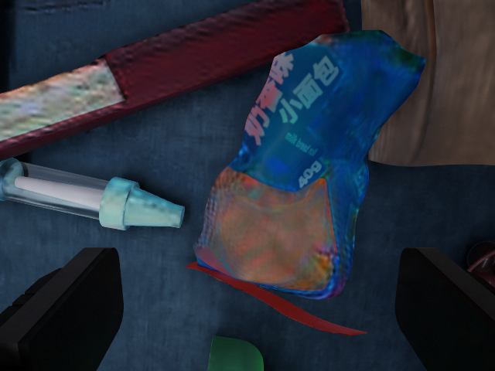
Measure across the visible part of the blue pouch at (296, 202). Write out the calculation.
True span ≈ 13.8 cm
Edges: (274, 308), (333, 34)
Span in pixels = sqrt((333 - 274)^2 + (308 - 34)^2) = 280 px
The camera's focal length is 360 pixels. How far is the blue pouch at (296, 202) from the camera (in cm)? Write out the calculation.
Depth = focal length * true span / span in pixels = 360 * 13.8 / 280 = 17.7 cm
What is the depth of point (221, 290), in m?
0.24
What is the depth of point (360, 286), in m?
0.24
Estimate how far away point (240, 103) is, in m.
0.22
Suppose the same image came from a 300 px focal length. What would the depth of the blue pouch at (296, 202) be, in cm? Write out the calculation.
Depth = focal length * true span / span in pixels = 300 * 13.8 / 280 = 14.8 cm
